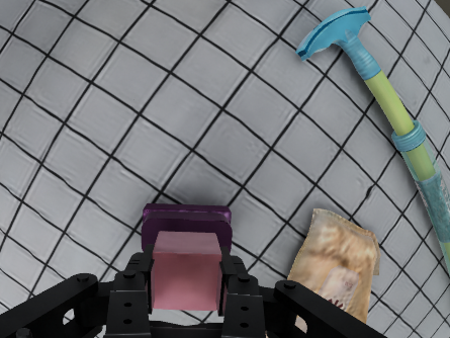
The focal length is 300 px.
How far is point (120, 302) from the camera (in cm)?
8.8
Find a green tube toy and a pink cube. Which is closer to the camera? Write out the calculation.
Green tube toy: pixel (320, 39), depth ≈ 17.5 cm
Pink cube: pixel (196, 282), depth ≈ 14.0 cm
Comparison: 14.0 < 17.5
Answer: pink cube
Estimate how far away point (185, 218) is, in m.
0.191
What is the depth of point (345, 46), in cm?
17.8
